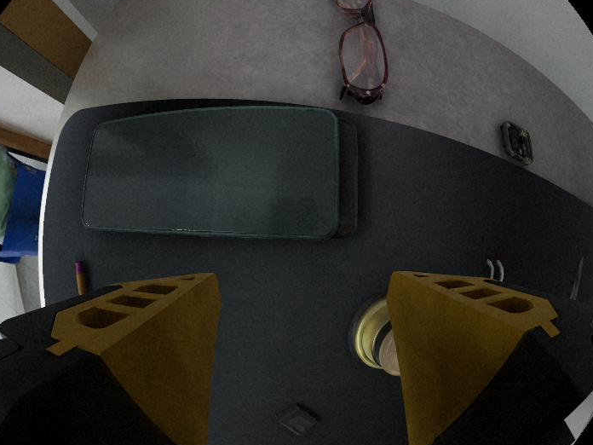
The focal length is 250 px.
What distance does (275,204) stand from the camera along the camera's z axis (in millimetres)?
134

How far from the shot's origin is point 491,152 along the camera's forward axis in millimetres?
166

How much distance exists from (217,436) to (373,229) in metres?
0.205

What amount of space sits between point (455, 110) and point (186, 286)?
8.95 inches

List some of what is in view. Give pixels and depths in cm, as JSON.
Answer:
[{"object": "small dark grey battery", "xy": [299, 421], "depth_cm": 14.1}, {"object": "green rectangular slab", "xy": [198, 152], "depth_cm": 13.3}, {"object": "red framed eyeglasses", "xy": [359, 53], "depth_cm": 14.0}]

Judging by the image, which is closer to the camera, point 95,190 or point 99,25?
point 95,190

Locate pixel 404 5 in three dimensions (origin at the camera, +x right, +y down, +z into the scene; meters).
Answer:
(0.115, -0.228, 0.171)

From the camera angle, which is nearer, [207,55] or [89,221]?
[89,221]

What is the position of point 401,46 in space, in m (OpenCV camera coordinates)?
(0.095, -0.156, 0.167)

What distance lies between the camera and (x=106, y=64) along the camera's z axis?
6.07 inches

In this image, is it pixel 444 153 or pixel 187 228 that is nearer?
pixel 187 228

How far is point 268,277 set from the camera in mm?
150

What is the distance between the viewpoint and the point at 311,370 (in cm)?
14.8

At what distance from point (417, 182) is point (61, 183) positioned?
29.0 centimetres

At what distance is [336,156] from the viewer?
0.446 feet

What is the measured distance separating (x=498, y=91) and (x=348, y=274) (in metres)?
0.247

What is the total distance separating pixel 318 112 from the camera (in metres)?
0.137

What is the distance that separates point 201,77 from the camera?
157mm
